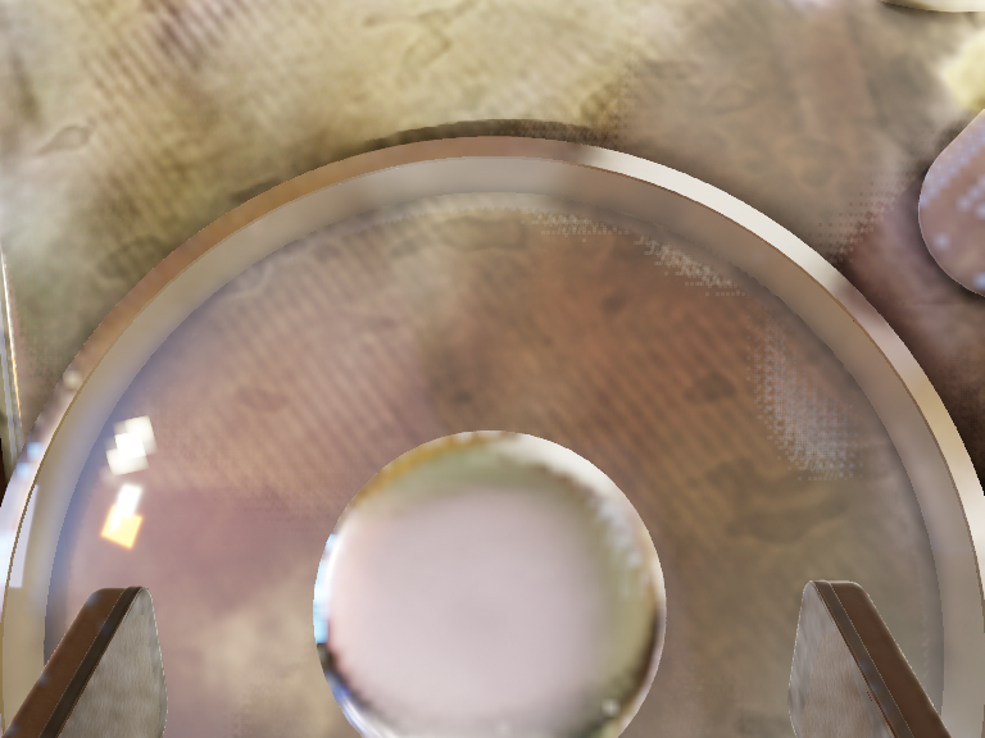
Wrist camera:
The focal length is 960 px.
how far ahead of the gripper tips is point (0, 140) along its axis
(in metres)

About 0.104 metres, forward only.

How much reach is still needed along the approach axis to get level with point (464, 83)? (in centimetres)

Looks like 11.2 centimetres.

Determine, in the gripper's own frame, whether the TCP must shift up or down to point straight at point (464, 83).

Move the gripper up.

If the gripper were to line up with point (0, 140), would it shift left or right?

Left!

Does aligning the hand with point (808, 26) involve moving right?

yes

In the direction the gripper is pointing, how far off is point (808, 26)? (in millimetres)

120 millimetres from the fingertips.

